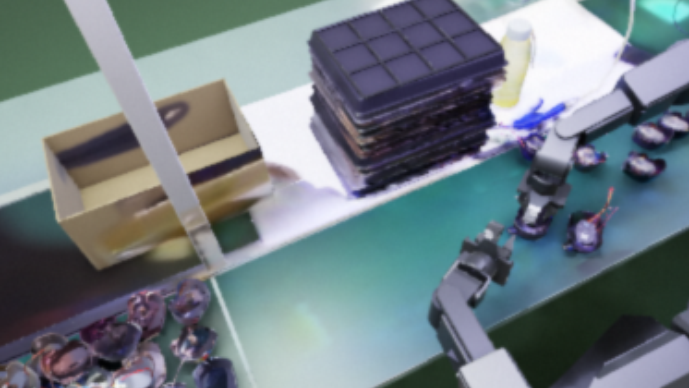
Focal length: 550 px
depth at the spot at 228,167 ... 123 centimeters
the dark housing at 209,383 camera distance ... 106 centimeters
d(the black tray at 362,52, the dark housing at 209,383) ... 75 centimeters
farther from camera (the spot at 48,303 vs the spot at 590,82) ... the spot at 590,82
